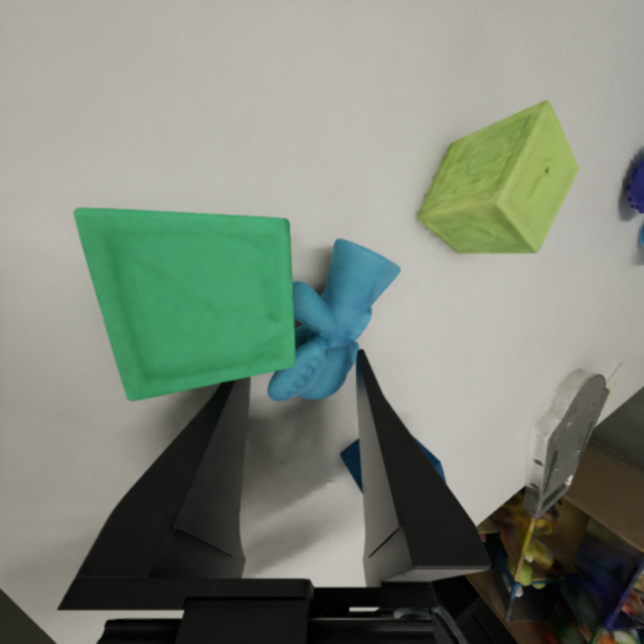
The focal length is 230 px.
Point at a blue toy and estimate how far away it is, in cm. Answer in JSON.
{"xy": [322, 362], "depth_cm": 11.3}
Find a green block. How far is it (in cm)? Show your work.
Position in the image: (217, 308)
Edges: (180, 212), (216, 383)
Size in pixels = sqrt((216 - 180)^2 + (383 - 212)^2) = 175 px
Physical size: about 5.3 cm
Distance = focal length * physical size / size in pixels = 230 * 5.3 / 175 = 7.0 cm
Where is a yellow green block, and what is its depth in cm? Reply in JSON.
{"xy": [493, 186], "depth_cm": 12.0}
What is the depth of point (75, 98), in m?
0.085
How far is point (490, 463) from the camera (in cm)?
31.9
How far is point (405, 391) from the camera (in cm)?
20.4
